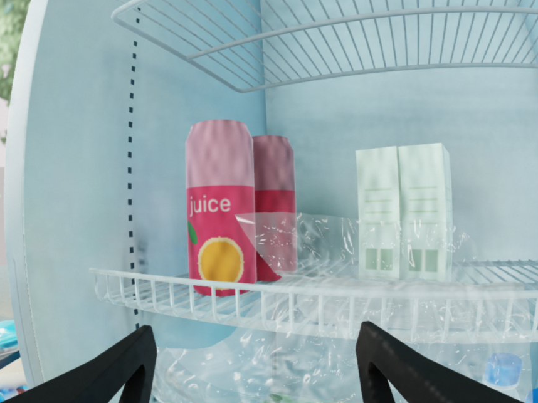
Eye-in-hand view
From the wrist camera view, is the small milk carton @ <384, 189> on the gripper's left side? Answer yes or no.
no
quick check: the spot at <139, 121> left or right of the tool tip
left
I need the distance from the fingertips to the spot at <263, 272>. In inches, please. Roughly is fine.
7 inches
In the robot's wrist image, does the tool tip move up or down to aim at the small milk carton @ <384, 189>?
up
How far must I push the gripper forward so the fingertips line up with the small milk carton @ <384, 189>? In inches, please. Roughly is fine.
5 inches
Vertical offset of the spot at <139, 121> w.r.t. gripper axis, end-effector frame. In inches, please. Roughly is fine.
2 inches up
